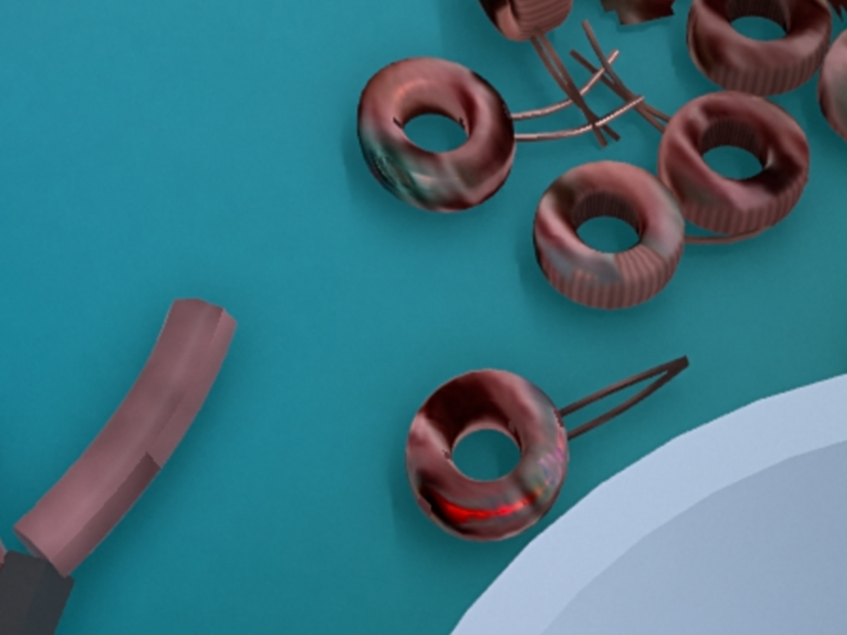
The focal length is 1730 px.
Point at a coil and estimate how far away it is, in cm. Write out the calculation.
Location: (725, 116)
Opposite edges: (658, 172), (808, 151)
Span in the image = √((808 − 658)² + (172 − 151)²) = 151 px
Real span ≈ 2.7 cm
Distance from the camera = focal length × real span ÷ span in the image = 1730 × 2.7 ÷ 151 = 30.9 cm
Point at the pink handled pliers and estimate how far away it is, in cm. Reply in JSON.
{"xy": [21, 584], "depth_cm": 28.2}
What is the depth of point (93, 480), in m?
0.29
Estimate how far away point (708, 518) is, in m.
0.16
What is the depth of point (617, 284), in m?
0.30
